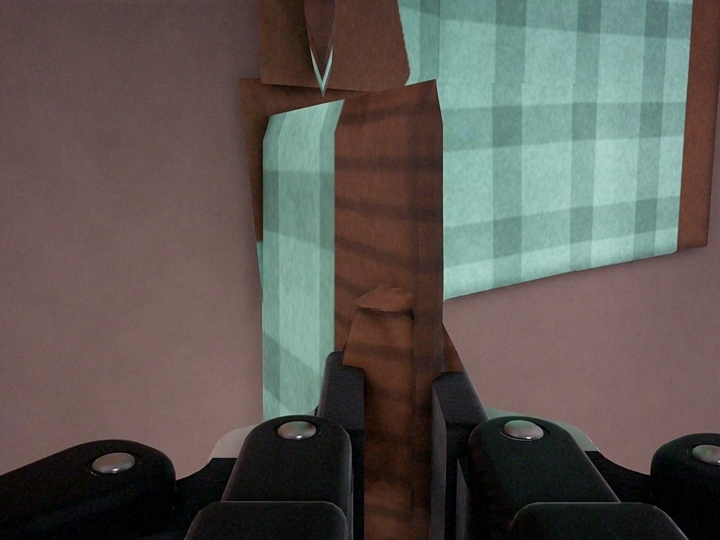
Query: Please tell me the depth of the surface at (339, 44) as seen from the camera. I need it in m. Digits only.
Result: 0.181
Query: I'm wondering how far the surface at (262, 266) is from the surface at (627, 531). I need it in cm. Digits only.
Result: 13.1
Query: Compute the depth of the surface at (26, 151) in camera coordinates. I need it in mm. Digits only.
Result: 173
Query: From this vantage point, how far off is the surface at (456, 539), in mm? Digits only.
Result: 85
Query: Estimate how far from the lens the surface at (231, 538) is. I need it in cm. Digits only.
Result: 4.8
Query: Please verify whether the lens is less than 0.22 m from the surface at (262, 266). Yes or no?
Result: yes
